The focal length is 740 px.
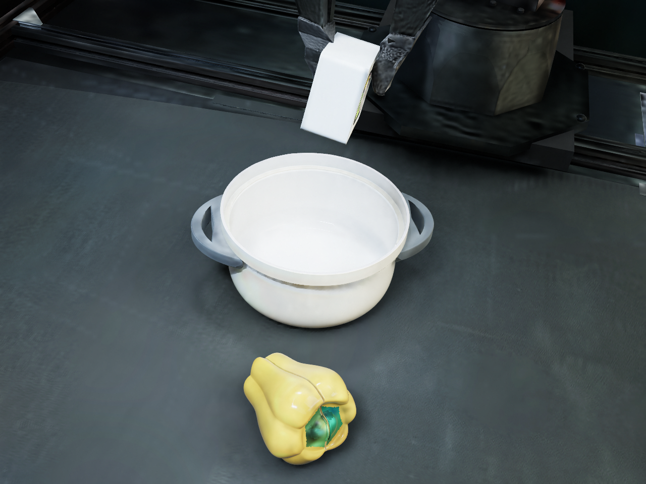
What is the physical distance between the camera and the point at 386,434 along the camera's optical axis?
1.342 ft

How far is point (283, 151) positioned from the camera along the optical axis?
60.4cm

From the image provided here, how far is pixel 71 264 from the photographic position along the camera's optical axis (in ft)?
1.607

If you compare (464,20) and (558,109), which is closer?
(464,20)

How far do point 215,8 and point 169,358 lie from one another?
479mm

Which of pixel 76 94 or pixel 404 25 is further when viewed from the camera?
pixel 76 94

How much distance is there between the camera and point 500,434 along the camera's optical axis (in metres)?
0.415

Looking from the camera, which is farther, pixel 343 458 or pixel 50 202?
pixel 50 202

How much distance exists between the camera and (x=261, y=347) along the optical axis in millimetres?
449

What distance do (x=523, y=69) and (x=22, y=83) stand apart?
1.405ft

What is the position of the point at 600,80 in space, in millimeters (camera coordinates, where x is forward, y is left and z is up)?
(737, -277, 161)

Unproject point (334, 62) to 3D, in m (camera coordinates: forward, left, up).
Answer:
(0.315, -0.005, 0.076)

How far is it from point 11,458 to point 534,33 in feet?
1.486

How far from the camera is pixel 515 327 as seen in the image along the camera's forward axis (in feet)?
1.563

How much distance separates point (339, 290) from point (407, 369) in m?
0.064

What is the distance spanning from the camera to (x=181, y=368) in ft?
1.420

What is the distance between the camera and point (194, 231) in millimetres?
449

